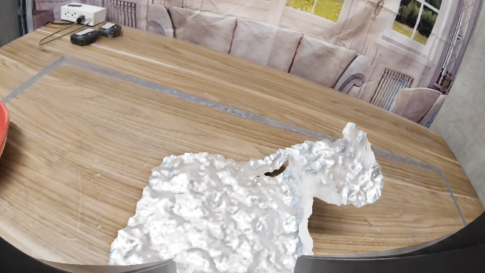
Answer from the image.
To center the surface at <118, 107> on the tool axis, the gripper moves 176 millimeters to the left and 13 millimeters up.
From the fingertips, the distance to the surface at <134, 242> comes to 181 millimeters.
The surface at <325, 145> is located 247 millimeters from the end effector's fingertips.
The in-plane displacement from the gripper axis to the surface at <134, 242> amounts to 95 millimeters to the left and 99 millimeters down.
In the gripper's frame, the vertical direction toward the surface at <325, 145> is down.
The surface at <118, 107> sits 387 millimeters from the camera.
